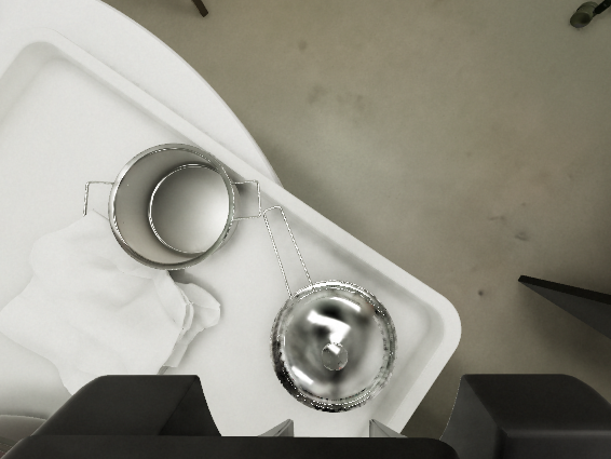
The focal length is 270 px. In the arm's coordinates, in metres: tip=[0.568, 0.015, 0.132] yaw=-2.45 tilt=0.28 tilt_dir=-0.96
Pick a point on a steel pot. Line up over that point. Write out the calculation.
Steel pot: at (177, 198)
Spot straight below the gripper: (328, 365)
Offset right in the picture ≈ -0.133 m
Offset up in the picture ≈ 0.127 m
Picture right, in the arm's axes = (cos(yaw), sin(yaw)) = (cos(-2.45), sin(-2.45)) = (-0.770, -0.638)
Picture up, in the arm's axes = (-sin(yaw), cos(yaw)) = (0.638, -0.770)
Move = offset right × picture right + offset up × picture up = -0.133 × (-0.770, -0.638) + 0.127 × (0.638, -0.770) = (0.183, -0.013) m
New position = tip + move = (0.568, 0.015) + (0.183, -0.013) = (0.751, 0.002) m
Distance to move = √(0.183² + (-0.013)²) = 0.183 m
Lined up already (within 0.02 m)? 0.183 ≥ 0.02, so no
